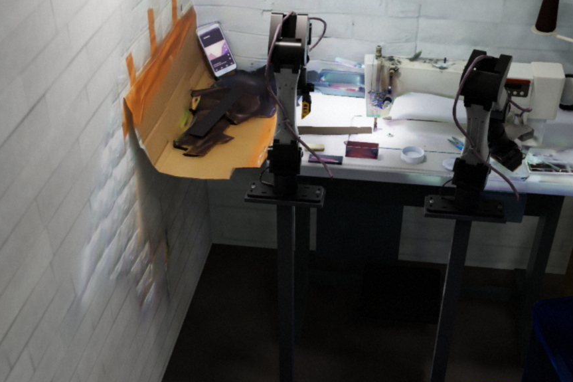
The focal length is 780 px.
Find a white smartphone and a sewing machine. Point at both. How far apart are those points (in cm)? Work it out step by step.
White smartphone: pixel (208, 36), depth ≈ 258.0 cm
Sewing machine: pixel (390, 78), depth ≈ 223.1 cm
Gap across the image ≈ 60.2 cm
Depth gap = 258.0 − 223.1 = 34.9 cm
Total distance = √(gap across the image² + depth gap²) = √(60.2² + 34.9²) = 69.6 cm
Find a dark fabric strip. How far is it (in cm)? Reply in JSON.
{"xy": [214, 116], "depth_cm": 237.1}
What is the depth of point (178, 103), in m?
2.37
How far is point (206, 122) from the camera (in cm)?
234.3
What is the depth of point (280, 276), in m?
2.27
